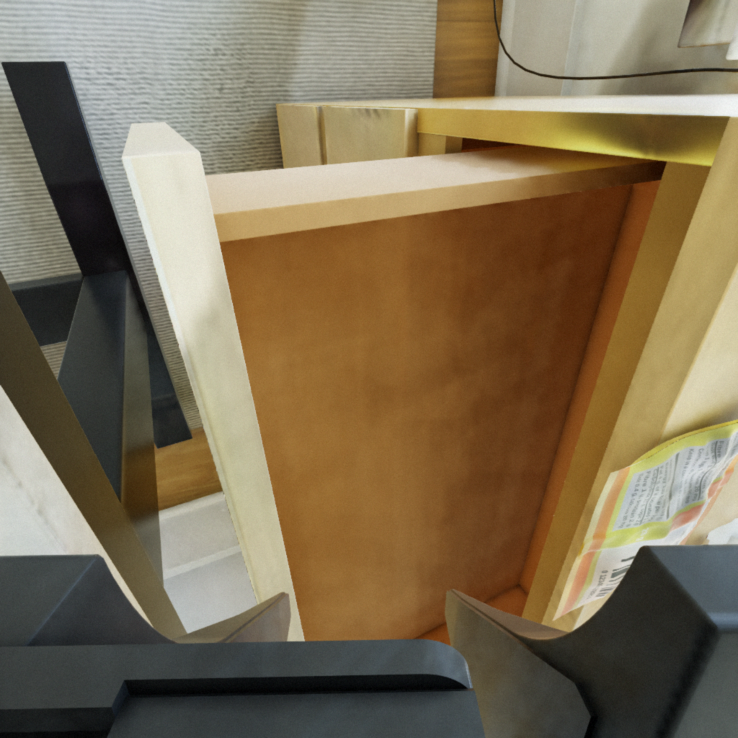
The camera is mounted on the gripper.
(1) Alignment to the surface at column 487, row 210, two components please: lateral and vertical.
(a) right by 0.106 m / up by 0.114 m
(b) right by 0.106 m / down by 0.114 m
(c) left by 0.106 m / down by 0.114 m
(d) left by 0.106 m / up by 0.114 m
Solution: a
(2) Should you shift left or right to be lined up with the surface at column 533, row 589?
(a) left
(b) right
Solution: b
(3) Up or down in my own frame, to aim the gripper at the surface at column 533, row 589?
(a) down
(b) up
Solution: a
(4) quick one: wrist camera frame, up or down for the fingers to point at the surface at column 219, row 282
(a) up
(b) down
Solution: a
